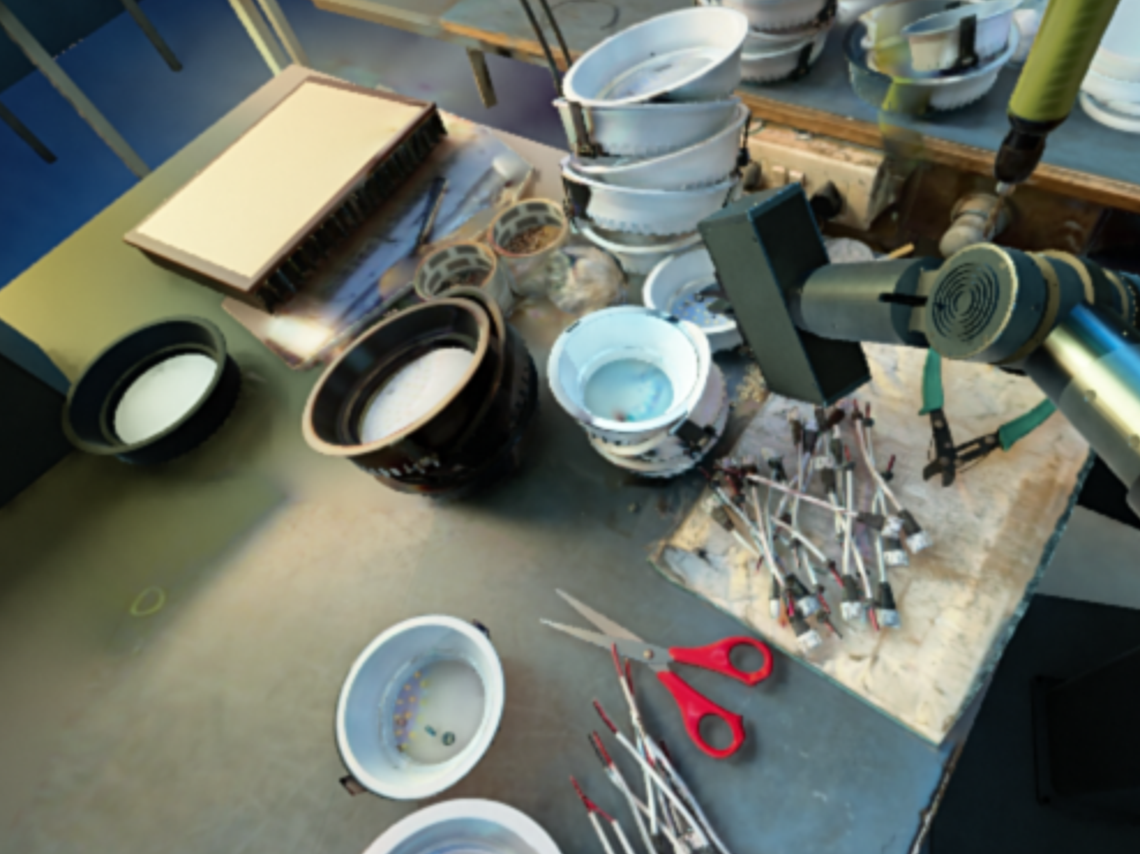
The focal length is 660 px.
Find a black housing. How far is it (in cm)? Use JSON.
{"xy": [141, 375], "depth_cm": 72.9}
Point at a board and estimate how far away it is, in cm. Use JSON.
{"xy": [977, 585], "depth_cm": 48.9}
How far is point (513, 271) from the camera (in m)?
0.69
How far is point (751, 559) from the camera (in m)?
0.53
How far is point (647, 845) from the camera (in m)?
0.43
